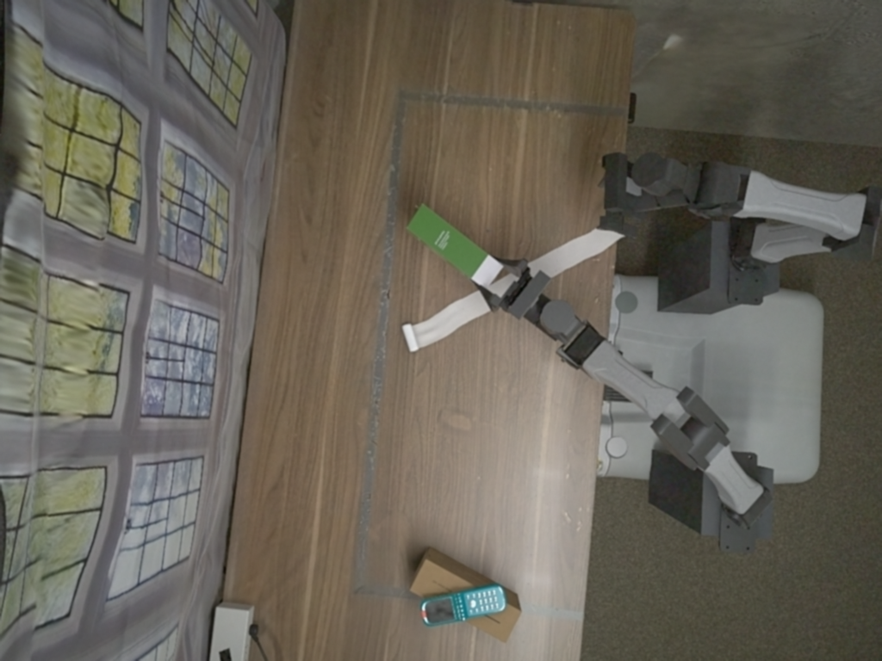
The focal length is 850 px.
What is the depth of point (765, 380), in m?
2.22
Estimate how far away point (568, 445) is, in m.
1.73
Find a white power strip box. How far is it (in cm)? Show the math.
Location: (229, 646)
Edge pixels: (213, 630), (256, 635)
Size in the image = sqrt((256 - 213)^2 + (635 - 630)^2) = 43 px
Physical size ≈ 8.5 cm
Distance from the camera = focal length * physical size / size in the image = 850 * 8.5 / 43 = 168.0 cm
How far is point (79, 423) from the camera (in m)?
1.05
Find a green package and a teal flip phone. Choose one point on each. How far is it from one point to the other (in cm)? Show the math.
Green package: at (433, 231), depth ≈ 159.3 cm
Teal flip phone: at (449, 613), depth ≈ 155.1 cm
Offset in the image plane ≈ 70.3 cm
Depth offset = 159.3 - 155.1 = 4.2 cm
Total distance = sqrt(offset in the image plane^2 + depth offset^2) = sqrt(70.3^2 + 4.2^2) = 70.4 cm
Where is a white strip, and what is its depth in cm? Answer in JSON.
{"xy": [426, 335], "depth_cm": 175.0}
